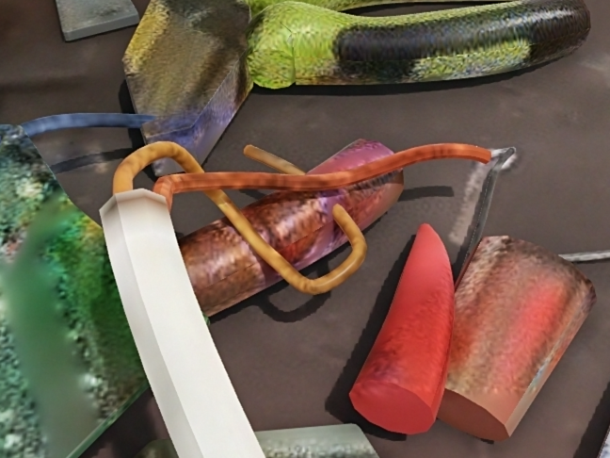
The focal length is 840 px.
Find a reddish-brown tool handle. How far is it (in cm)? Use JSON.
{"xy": [498, 346], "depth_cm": 15.2}
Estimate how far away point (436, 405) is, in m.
0.145
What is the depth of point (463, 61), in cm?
20.8
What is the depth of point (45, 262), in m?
0.146
